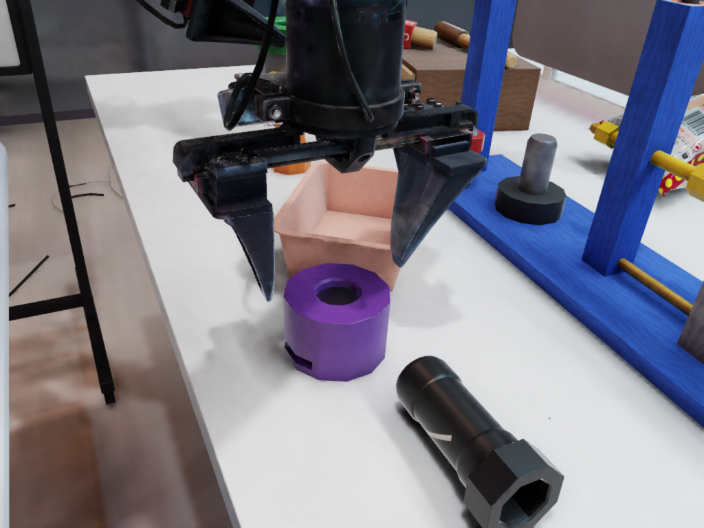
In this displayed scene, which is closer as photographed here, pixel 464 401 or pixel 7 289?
pixel 464 401

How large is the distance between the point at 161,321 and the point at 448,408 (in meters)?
1.414

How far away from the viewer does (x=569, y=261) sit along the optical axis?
1.543 ft

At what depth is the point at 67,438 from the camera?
49.42 inches

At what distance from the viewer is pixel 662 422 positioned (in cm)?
34.8

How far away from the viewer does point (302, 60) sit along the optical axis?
10.86 inches

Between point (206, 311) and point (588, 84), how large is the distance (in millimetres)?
816

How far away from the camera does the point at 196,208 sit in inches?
21.56

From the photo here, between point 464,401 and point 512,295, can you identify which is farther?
point 512,295

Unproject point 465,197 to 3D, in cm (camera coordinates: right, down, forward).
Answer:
(10.6, -6.2, 56.1)

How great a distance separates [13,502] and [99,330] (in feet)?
1.394

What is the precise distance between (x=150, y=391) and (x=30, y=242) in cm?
85.2

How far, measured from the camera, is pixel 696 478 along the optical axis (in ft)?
1.033

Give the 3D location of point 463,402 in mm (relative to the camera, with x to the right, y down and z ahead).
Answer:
(57, 70, 305)

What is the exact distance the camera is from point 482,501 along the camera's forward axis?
265 millimetres

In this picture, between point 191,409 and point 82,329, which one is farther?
point 82,329

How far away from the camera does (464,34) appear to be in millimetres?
798
